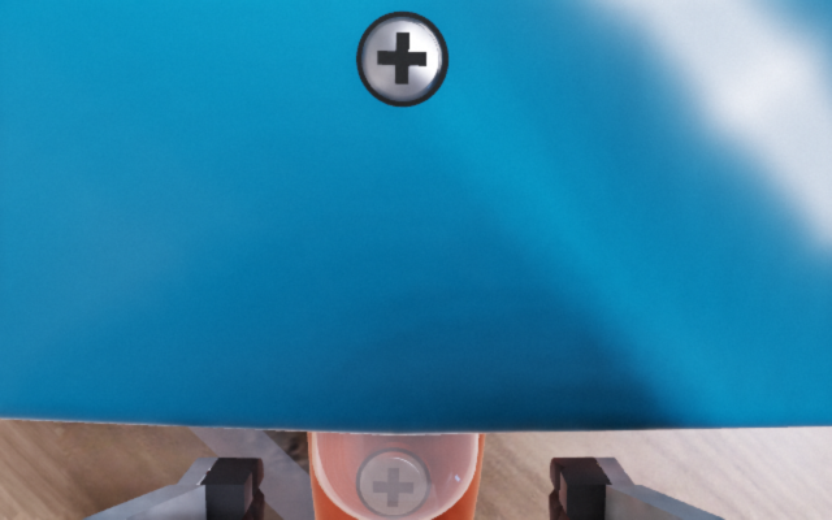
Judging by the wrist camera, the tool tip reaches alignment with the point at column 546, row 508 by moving down.
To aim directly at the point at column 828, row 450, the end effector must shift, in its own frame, down.
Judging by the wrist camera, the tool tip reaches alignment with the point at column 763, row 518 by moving down.
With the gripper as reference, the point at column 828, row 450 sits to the right.
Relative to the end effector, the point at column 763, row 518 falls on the right.
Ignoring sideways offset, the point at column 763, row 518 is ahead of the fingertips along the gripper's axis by 11 centimeters.
